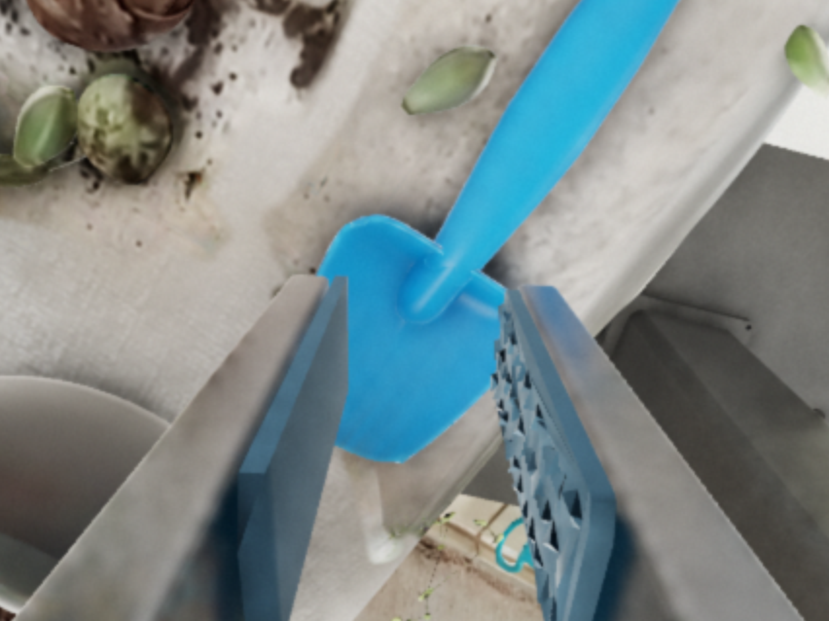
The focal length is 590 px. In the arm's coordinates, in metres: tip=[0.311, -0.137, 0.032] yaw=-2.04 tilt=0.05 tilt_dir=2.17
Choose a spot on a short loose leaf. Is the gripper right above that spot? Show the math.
Short loose leaf: at (806, 41)
Going straight down, the gripper lands at: (431, 198)
Offset right in the image: about 0.102 m
Offset up in the image: about 0.049 m
Image right, in the arm's axes = (cos(yaw), sin(yaw)) = (cos(-2.04), sin(-2.04)) = (-0.452, -0.892)
Image up, in the arm's axes = (-sin(yaw), cos(yaw)) = (0.892, -0.452)
Move = offset right * image right + offset up * image up = 0.102 * (-0.452, -0.892) + 0.049 * (0.892, -0.452) = (-0.002, -0.113) m
Target = tip + move = (0.311, -0.137) + (-0.002, -0.113) = (0.309, -0.250) m
Length of the move = sqrt((-0.002)^2 + (-0.113)^2) = 0.113 m
Lined up (within 0.02 m)? 0.113 >= 0.02, so no
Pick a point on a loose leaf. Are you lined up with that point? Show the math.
Loose leaf: at (432, 86)
Going straight down, the gripper lands at: (431, 198)
Offset right in the image: about -0.002 m
Offset up in the image: about 0.034 m
Image right, in the arm's axes = (cos(yaw), sin(yaw)) = (cos(-2.04), sin(-2.04)) = (-0.452, -0.892)
Image up, in the arm's axes = (-sin(yaw), cos(yaw)) = (0.892, -0.452)
Move = offset right * image right + offset up * image up = -0.002 * (-0.452, -0.892) + 0.034 * (0.892, -0.452) = (0.031, -0.014) m
Target = tip + move = (0.311, -0.137) + (0.031, -0.014) = (0.342, -0.151) m
Length of the move = sqrt(0.031^2 + (-0.014)^2) = 0.034 m
Lined up (within 0.02 m)? 0.034 >= 0.02, so no
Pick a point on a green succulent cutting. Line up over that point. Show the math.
Green succulent cutting: at (119, 106)
Going straight down, the gripper lands at: (431, 198)
Offset right in the image: about -0.095 m
Offset up in the image: about 0.025 m
Image right, in the arm's axes = (cos(yaw), sin(yaw)) = (cos(-2.04), sin(-2.04)) = (-0.452, -0.892)
Image up, in the arm's axes = (-sin(yaw), cos(yaw)) = (0.892, -0.452)
Move = offset right * image right + offset up * image up = -0.095 * (-0.452, -0.892) + 0.025 * (0.892, -0.452) = (0.065, 0.073) m
Target = tip + move = (0.311, -0.137) + (0.065, 0.073) = (0.376, -0.064) m
Length of the move = sqrt(0.065^2 + 0.073^2) = 0.098 m
Already lined up (within 0.02 m)? 0.098 >= 0.02, so no
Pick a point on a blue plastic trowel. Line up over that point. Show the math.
Blue plastic trowel: at (431, 331)
Going straight down, the gripper lands at: (431, 198)
Offset right in the image: about 0.002 m
Offset up in the image: about -0.047 m
Image right, in the arm's axes = (cos(yaw), sin(yaw)) = (cos(-2.04), sin(-2.04)) = (-0.452, -0.892)
Image up, in the arm's axes = (-sin(yaw), cos(yaw)) = (0.892, -0.452)
Move = offset right * image right + offset up * image up = 0.002 * (-0.452, -0.892) + (-0.047) * (0.892, -0.452) = (-0.043, 0.019) m
Target = tip + move = (0.311, -0.137) + (-0.043, 0.019) = (0.268, -0.118) m
Length of the move = sqrt((-0.043)^2 + 0.019^2) = 0.047 m
Already lined up (within 0.02 m)? 0.047 >= 0.02, so no
